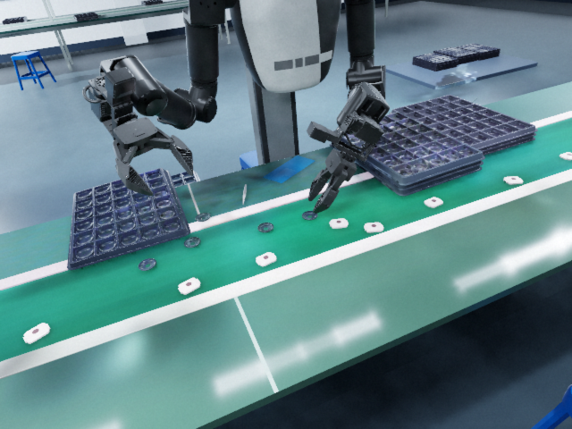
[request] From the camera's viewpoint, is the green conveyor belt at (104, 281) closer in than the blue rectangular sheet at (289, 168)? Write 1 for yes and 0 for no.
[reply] 1
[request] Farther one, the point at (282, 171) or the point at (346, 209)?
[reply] It's the point at (282, 171).
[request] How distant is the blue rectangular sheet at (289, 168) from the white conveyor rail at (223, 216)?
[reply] ~0.332 m
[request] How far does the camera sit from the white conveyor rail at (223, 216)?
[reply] Roughly 1.131 m from the viewpoint.
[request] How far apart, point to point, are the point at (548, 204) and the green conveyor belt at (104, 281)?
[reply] Around 1.188 m.
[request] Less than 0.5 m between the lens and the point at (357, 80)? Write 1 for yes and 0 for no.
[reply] 0
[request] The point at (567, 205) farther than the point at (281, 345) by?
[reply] Looks like 0.291 m.
